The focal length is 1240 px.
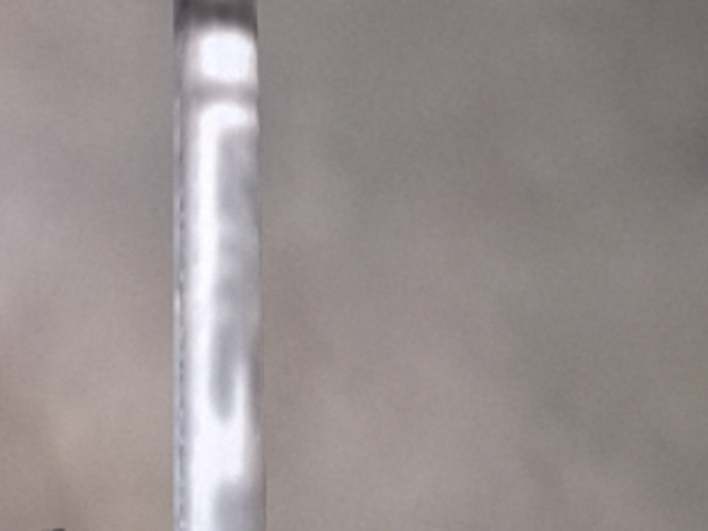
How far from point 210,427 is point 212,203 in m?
0.025

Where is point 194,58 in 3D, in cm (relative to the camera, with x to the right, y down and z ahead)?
(-1.9, -2.4, 14.3)

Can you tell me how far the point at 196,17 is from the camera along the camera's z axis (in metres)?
0.143

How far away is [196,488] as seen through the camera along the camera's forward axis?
140mm

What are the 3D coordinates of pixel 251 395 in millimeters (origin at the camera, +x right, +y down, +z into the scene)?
(-12, 15, 142)

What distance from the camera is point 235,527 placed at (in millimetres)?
140

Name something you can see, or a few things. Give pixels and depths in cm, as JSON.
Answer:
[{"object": "white marker", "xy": [208, 231], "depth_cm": 14.1}]

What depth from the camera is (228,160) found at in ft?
0.467

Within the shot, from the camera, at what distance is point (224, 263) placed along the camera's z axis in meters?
0.141

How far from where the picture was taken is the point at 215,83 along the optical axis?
0.143 meters

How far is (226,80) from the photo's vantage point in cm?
14.3

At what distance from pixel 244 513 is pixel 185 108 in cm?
4.7

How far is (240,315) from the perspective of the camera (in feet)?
0.464
